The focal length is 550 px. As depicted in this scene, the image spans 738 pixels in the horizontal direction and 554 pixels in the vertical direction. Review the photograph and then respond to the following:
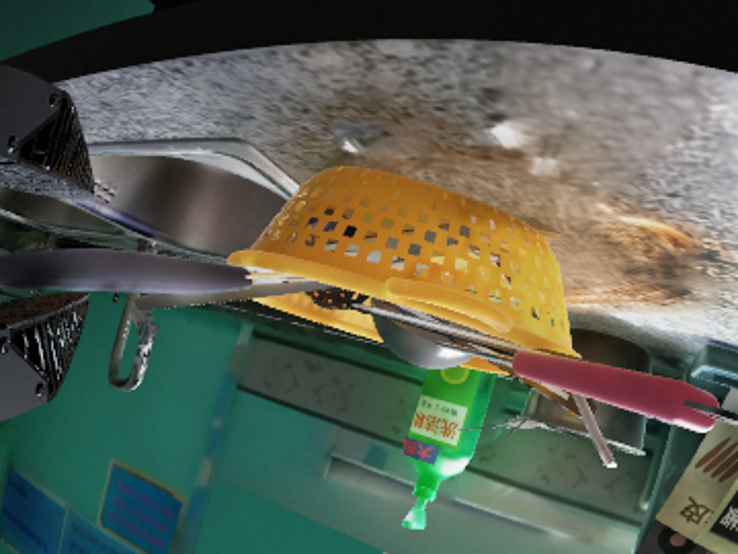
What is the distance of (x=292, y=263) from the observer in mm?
271

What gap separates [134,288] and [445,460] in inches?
20.38

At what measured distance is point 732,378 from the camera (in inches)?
19.23

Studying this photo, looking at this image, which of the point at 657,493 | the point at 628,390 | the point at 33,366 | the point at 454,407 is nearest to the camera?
the point at 33,366

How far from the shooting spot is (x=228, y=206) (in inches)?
32.17

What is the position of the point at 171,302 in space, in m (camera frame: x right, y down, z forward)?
(-0.119, 0.014, 0.318)

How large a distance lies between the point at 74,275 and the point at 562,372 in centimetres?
18.8

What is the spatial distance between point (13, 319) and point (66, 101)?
0.065m

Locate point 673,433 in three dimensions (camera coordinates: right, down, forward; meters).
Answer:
(0.331, 0.151, 0.516)

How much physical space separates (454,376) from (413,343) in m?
0.289

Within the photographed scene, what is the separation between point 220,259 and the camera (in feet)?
2.724

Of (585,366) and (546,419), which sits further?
(546,419)

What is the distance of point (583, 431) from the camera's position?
0.520 metres

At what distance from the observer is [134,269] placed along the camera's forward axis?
20.8cm

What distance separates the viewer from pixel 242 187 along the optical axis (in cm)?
81.4

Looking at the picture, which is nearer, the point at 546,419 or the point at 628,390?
the point at 628,390

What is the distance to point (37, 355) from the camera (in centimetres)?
13.2

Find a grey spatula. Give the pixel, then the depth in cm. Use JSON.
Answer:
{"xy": [146, 273], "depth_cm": 21.2}

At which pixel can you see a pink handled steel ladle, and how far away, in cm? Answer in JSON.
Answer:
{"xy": [642, 390], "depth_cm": 15.3}

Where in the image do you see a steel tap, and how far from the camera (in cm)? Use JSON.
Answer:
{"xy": [124, 382], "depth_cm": 70.0}

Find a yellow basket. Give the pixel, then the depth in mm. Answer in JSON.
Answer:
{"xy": [374, 208], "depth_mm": 298}
